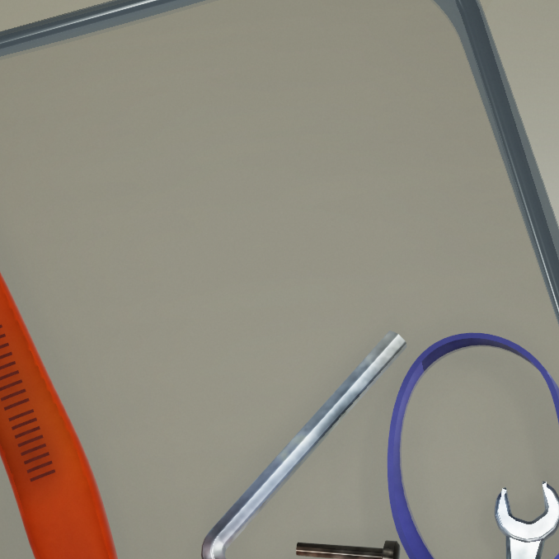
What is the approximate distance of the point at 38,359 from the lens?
1.680 feet

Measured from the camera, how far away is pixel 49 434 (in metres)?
0.505

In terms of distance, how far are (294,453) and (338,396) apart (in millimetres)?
13

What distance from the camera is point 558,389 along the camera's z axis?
0.514 meters

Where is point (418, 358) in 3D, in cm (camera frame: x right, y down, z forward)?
(2.4, 1.4, 51.4)

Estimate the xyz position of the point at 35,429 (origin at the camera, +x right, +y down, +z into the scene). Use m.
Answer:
(-0.042, 0.026, 0.505)

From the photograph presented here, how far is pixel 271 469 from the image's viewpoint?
50.8 cm

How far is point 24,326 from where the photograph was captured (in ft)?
1.690

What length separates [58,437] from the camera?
19.87 inches

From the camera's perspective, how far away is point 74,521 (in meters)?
0.498

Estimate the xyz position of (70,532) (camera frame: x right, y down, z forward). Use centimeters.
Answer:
(-3.6, 4.3, 49.8)

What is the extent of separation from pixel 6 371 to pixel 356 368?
0.203 ft

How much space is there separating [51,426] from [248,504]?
0.121 ft

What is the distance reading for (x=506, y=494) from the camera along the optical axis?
0.508 meters

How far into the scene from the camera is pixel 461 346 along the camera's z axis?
1.702 feet
